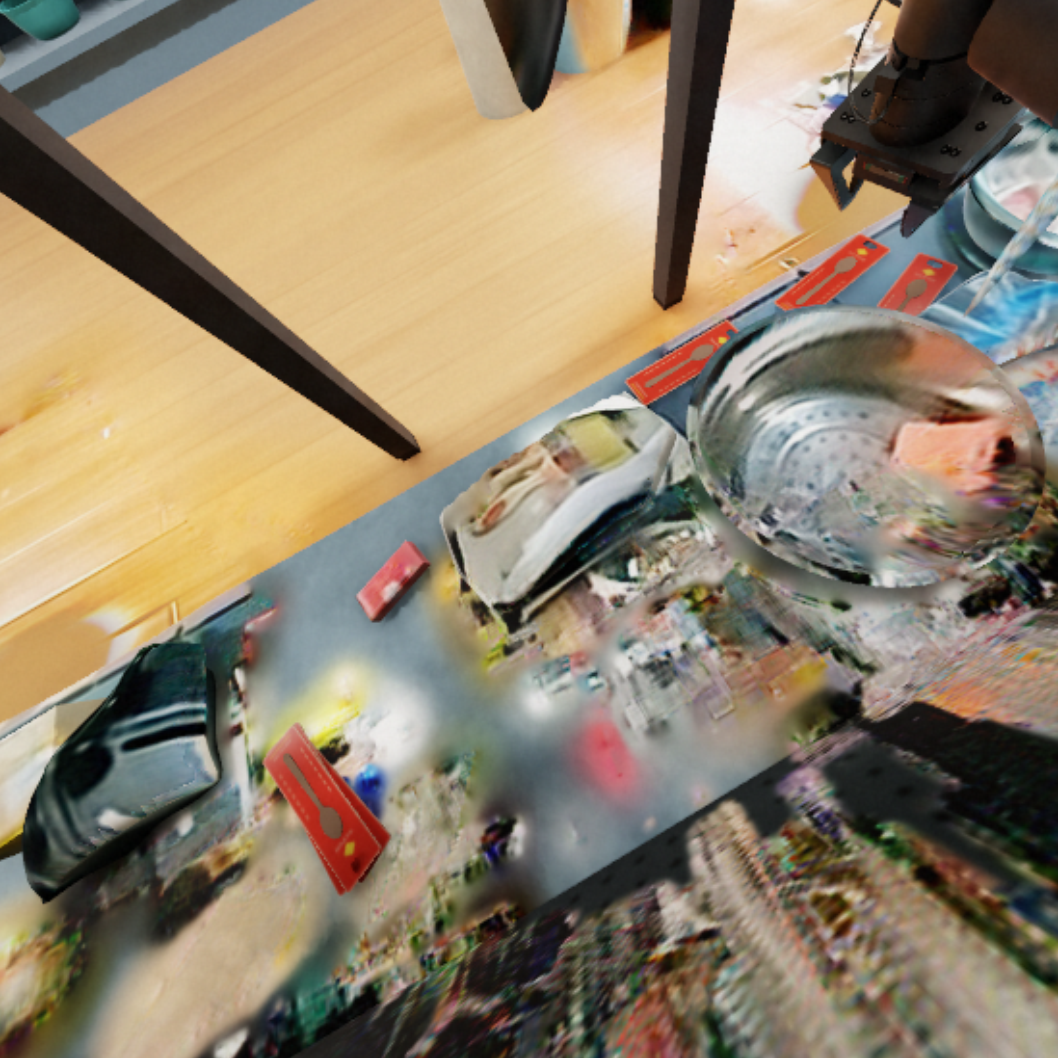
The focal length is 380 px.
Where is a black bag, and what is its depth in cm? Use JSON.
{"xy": [110, 783], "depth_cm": 32.3}
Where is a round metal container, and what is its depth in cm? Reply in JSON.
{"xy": [850, 438], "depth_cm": 40.1}
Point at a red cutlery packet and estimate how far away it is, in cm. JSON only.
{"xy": [850, 257], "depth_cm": 47.3}
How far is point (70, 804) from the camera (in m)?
0.32
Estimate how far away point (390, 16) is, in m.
1.34
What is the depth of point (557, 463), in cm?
39.0
